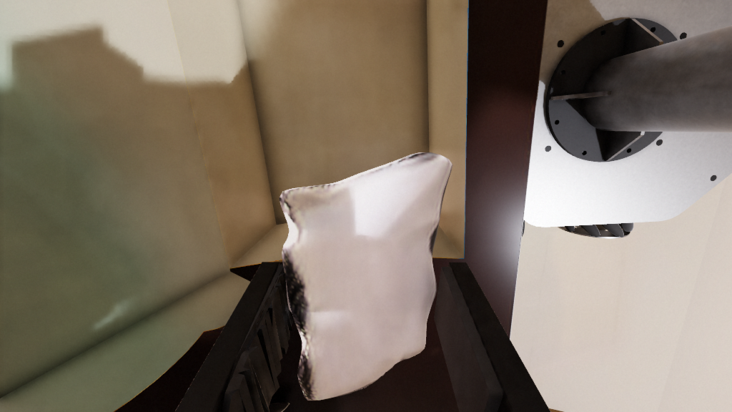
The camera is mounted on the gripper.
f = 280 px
pixel 671,11 compared to the white pack at 334,229, nearer ... the white pack at 334,229
Euclidean distance the white pack at 334,229 to pixel 461,264 ... 4.9 centimeters
pixel 213,258 range from camera ... 13.6 centimeters
